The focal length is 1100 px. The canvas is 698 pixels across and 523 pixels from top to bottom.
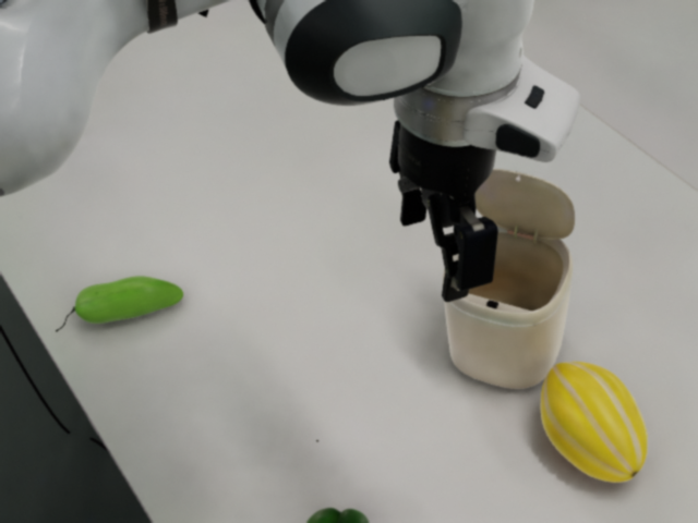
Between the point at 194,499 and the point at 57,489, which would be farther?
the point at 57,489

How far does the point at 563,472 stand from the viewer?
1163 mm

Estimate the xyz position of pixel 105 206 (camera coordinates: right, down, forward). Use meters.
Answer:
(-0.333, -0.075, 1.503)

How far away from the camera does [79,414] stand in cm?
221.1

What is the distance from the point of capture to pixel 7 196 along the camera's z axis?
1.534m

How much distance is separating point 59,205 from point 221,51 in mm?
383

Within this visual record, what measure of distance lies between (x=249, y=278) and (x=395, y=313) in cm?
19.6

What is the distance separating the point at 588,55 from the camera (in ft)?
5.375

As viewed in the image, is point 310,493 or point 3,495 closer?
point 310,493

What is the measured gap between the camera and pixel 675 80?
1583 mm

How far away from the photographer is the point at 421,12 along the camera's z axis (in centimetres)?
67.4

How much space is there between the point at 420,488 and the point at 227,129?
25.93 inches

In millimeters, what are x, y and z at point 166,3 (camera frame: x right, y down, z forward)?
(-124, -175, 746)

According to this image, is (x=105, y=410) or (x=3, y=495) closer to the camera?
(x=105, y=410)

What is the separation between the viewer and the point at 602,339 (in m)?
1.277

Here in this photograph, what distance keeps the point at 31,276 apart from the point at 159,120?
32.7 cm

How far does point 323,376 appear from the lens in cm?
127.6
